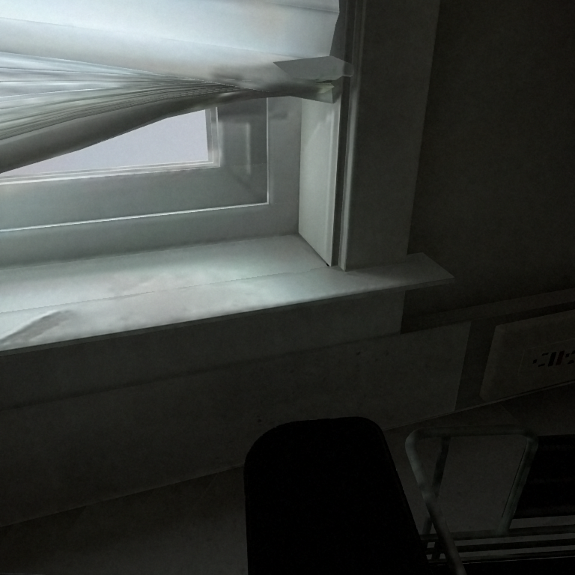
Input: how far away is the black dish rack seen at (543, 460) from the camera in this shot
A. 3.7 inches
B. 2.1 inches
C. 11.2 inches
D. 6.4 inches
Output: C
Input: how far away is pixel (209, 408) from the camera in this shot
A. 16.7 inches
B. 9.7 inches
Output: A
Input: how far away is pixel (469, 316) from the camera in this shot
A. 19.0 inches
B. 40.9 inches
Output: A
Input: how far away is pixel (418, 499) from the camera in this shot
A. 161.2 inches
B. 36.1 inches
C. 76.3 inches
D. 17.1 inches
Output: D
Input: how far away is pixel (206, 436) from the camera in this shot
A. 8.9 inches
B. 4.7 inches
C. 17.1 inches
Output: C
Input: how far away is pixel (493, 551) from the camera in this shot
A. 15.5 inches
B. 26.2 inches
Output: A
